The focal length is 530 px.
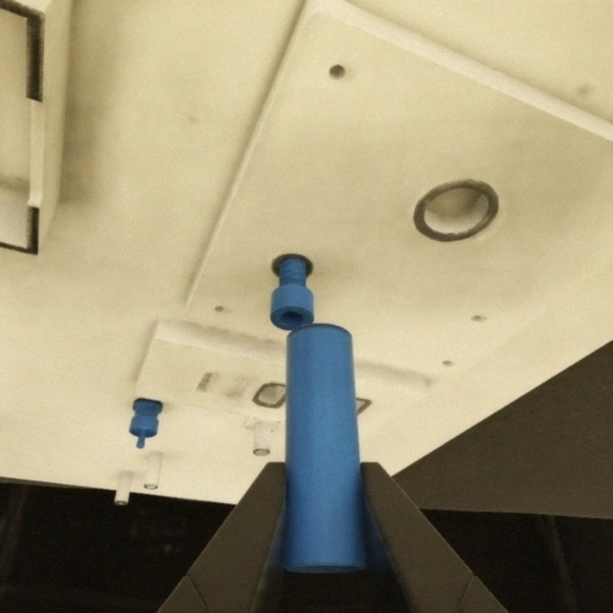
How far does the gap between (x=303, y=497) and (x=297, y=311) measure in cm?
5.7

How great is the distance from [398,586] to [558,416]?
236 millimetres

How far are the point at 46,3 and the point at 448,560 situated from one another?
0.367 feet

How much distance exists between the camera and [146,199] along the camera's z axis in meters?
0.150

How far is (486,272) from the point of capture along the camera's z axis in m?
0.162

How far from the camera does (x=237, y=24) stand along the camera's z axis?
4.37 inches

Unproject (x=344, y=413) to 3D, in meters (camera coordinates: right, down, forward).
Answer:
(0.008, 0.022, 0.109)

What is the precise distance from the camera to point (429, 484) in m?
0.364

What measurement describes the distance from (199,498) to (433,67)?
333 mm

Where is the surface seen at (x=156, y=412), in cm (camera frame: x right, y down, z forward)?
(-7.0, 4.9, 24.7)

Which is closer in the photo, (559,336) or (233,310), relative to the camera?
(233,310)

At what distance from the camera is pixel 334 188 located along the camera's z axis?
5.32 inches

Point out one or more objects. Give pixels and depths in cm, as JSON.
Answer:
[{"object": "small blue peg", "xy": [297, 311], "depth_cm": 14.5}, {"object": "blue cylinder", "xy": [313, 509], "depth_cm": 9.8}, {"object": "small blue connector", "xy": [148, 408], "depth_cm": 24.4}]

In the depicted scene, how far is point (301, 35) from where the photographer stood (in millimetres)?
104

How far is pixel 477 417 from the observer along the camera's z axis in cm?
26.5

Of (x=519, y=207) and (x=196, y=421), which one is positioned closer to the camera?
(x=519, y=207)

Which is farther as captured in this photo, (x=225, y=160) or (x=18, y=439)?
(x=18, y=439)

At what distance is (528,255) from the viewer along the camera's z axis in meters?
0.156
